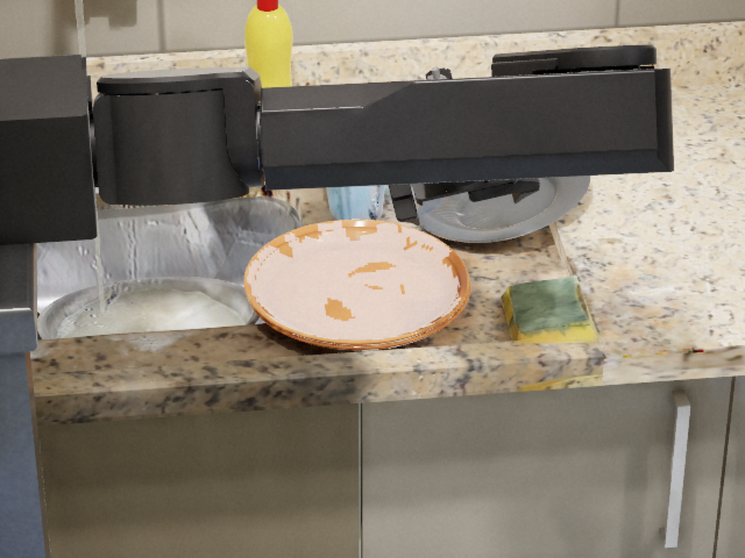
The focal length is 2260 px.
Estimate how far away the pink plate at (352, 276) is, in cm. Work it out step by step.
Physical size ≈ 24.8 cm
Edges: (243, 282), (469, 282)
Size in the image = 469 − 243 = 226 px
Distance = focal length × physical size ÷ size in the image = 2260 × 24.8 ÷ 226 = 248.0 cm
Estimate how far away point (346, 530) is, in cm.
254.3
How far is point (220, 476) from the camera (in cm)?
247.9
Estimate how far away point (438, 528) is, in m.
2.56
